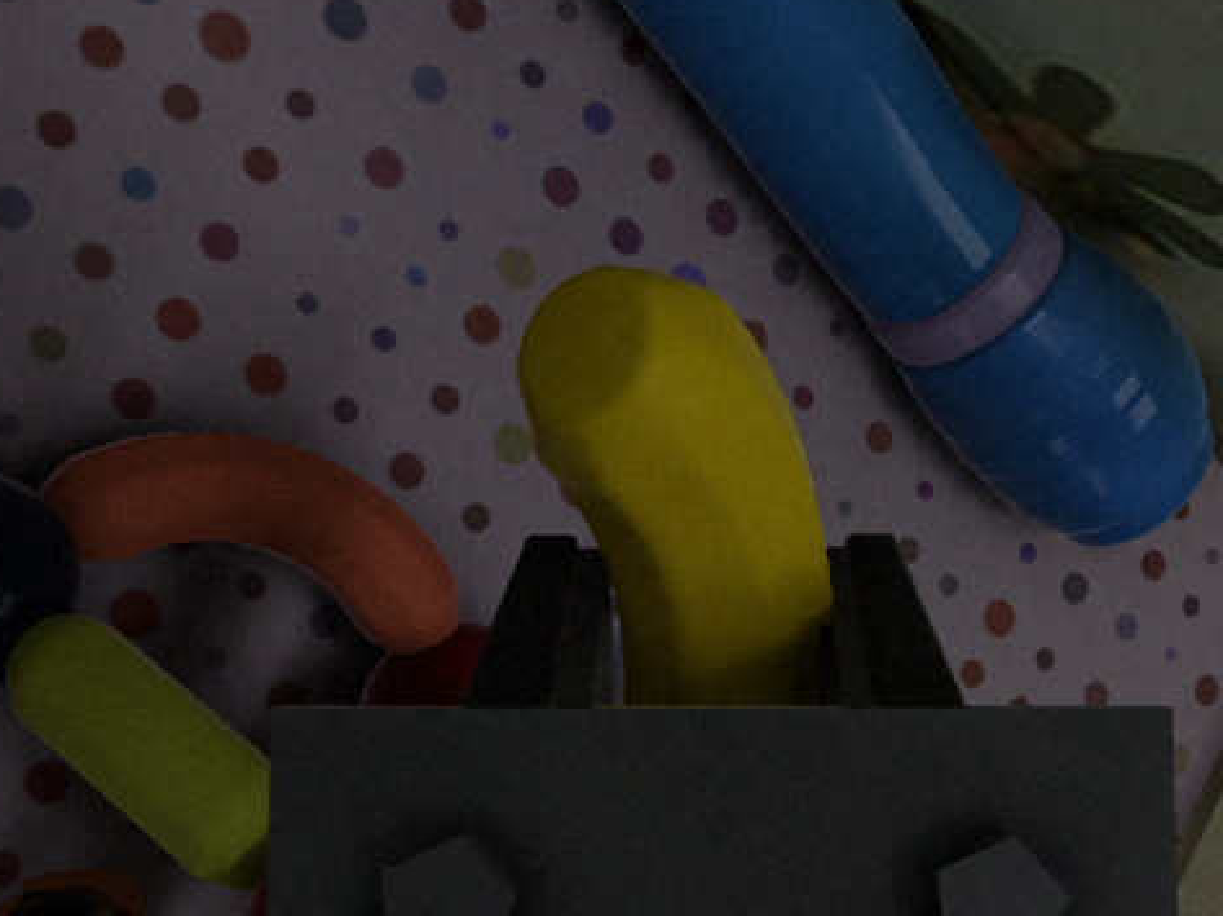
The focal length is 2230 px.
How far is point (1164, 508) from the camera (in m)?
0.46
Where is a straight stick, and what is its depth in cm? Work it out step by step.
Pixel: (146, 764)
Edge pixels: (107, 796), (196, 698)
Size in the image = sqrt((196 - 107)^2 + (796 - 698)^2) = 132 px
Actual size ≈ 1.8 cm
Distance = focal length * actual size / size in the image = 2230 * 1.8 / 132 = 30.4 cm
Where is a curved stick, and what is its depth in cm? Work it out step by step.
Pixel: (146, 500)
Edge pixels: (57, 466), (457, 582)
Size in the image = sqrt((457 - 57)^2 + (582 - 466)^2) = 416 px
Actual size ≈ 7.1 cm
Distance = focal length * actual size / size in the image = 2230 * 7.1 / 416 = 38.1 cm
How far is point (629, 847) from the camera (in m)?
0.07
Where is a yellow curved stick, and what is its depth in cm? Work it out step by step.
Pixel: (678, 425)
Edge pixels: (587, 525), (803, 452)
Size in the image = sqrt((803 - 587)^2 + (525 - 452)^2) = 228 px
Actual size ≈ 1.8 cm
Distance = focal length * actual size / size in the image = 2230 * 1.8 / 228 = 17.6 cm
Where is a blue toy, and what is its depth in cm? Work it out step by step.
Pixel: (1058, 394)
Edge pixels: (770, 196), (930, 56)
Size in the image = sqrt((930 - 770)^2 + (196 - 56)^2) = 213 px
Actual size ≈ 4.0 cm
Distance = focal length * actual size / size in the image = 2230 * 4.0 / 213 = 41.9 cm
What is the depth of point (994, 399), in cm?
44.2
